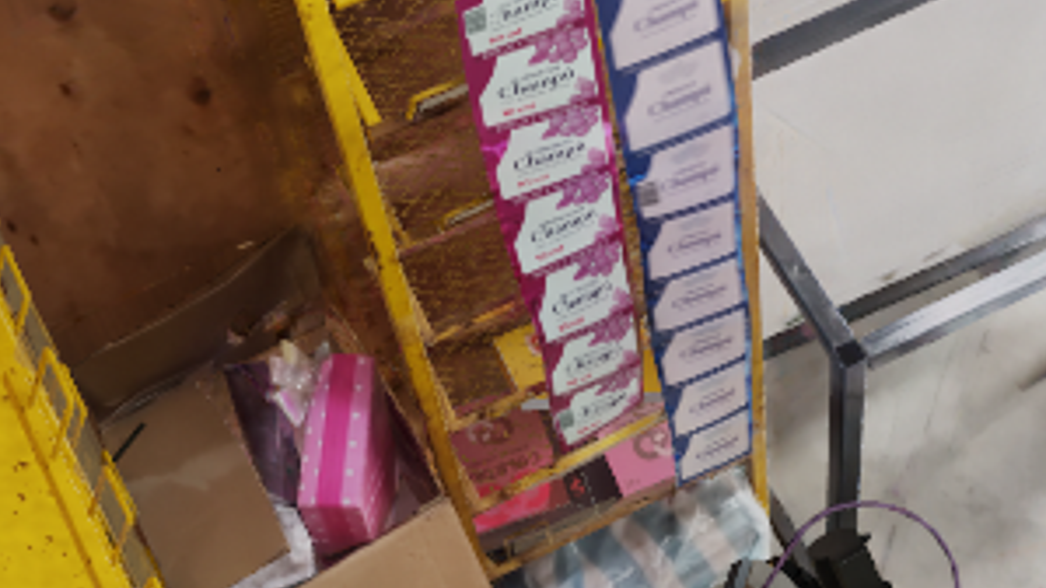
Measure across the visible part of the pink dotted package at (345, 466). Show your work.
Real size ≈ 19.1 cm
Edge pixels: (319, 347), (362, 545)
Apparent size = √((362 - 319)² + (545 - 347)²) = 203 px
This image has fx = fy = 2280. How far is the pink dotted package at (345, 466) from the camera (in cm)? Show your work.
Depth = focal length × real size / apparent size = 2280 × 19.1 / 203 = 214.5 cm
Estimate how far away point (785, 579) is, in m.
2.341
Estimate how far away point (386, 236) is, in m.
1.849
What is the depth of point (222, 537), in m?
2.127
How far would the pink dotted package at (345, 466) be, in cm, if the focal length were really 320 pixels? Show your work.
Depth = focal length × real size / apparent size = 320 × 19.1 / 203 = 30.1 cm
